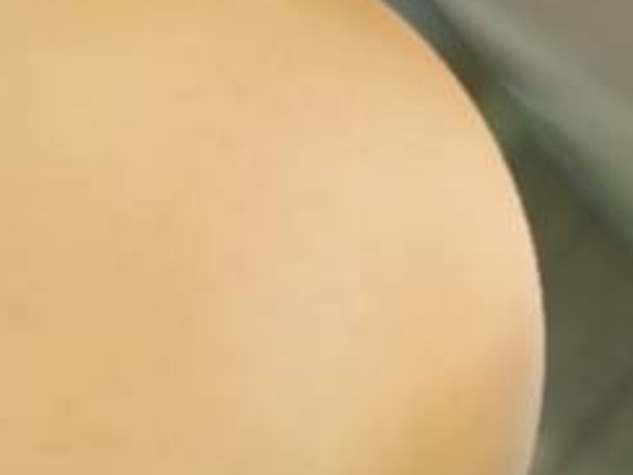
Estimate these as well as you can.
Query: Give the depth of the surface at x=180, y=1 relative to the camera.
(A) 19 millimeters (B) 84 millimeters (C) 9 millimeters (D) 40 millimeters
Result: (B) 84 millimeters
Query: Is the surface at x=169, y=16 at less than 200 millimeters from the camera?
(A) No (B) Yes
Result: (B) Yes
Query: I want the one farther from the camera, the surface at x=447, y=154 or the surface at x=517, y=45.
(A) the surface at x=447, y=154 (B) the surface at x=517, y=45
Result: (B) the surface at x=517, y=45
